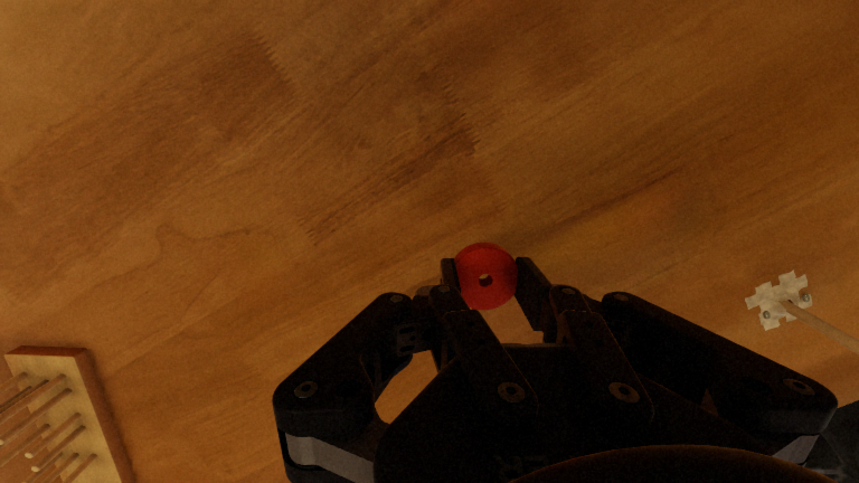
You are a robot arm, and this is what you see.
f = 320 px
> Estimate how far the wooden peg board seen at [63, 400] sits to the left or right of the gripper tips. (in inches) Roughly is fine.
left by 13 inches
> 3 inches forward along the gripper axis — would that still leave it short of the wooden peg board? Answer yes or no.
no
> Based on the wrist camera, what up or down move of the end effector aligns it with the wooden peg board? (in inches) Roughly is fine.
down by 5 inches
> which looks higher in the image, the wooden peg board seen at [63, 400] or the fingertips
the fingertips
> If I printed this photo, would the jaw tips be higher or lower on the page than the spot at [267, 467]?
higher
